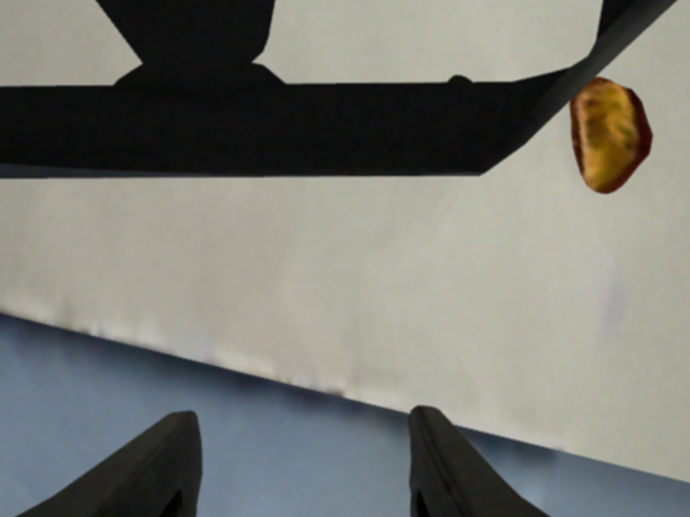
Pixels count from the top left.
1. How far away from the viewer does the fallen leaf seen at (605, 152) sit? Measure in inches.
Roughly 6.7 in
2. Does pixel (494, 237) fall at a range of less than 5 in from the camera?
No
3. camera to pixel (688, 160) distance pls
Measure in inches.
Roughly 6.7 in
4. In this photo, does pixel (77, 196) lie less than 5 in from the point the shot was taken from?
No
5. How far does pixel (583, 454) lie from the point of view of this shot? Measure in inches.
Roughly 6.0 in
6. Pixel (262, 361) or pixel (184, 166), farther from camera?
Pixel (262, 361)
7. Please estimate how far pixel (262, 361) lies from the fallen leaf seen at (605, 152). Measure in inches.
Roughly 4.8 in
